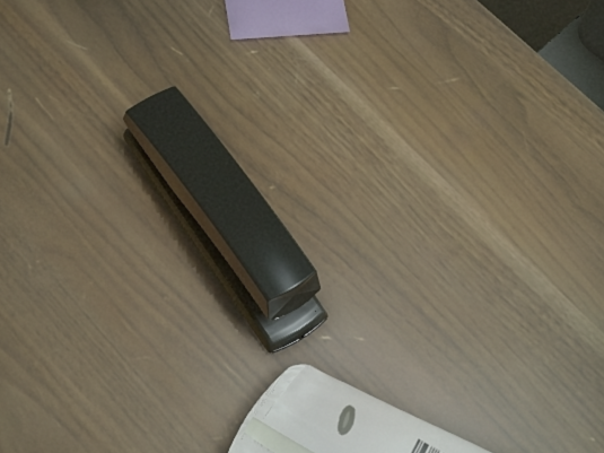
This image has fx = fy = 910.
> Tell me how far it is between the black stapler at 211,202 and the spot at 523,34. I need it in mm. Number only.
1308
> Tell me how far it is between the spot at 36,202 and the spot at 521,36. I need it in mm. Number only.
1291
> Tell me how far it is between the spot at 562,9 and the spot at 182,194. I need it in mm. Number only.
1360
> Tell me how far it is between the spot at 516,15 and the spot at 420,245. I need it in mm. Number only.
1257
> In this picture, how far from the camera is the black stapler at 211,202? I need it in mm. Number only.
455
